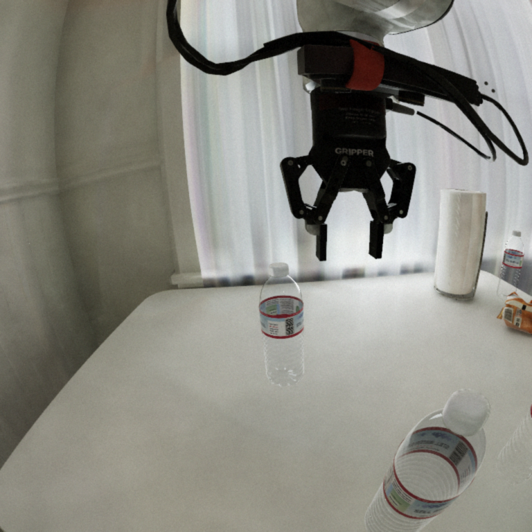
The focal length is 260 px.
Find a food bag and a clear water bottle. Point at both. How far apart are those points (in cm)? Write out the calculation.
Food bag: pixel (515, 317), depth ≈ 39.9 cm
Clear water bottle: pixel (287, 352), depth ≈ 36.4 cm
Offset across the image ≈ 53.0 cm
Depth offset = 39.9 - 36.4 = 3.5 cm
Straight-line distance = √(offset across the image² + depth offset²) = √(53.0² + 3.5²) = 53.1 cm
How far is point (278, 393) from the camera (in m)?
0.379
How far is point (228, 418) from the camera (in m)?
0.334
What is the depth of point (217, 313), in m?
0.654
